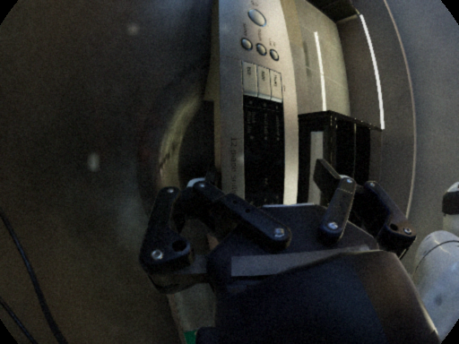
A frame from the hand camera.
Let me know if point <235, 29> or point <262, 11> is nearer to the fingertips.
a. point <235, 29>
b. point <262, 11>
a
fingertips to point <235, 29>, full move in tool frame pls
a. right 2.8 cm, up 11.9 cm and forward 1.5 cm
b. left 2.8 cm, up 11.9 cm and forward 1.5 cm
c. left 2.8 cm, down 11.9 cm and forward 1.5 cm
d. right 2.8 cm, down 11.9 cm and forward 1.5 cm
b
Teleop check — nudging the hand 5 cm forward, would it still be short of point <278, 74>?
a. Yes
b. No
b
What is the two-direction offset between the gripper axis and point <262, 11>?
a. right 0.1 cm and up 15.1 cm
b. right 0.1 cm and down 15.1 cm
a
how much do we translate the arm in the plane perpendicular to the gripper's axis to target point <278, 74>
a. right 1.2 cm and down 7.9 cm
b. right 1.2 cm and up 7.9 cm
b
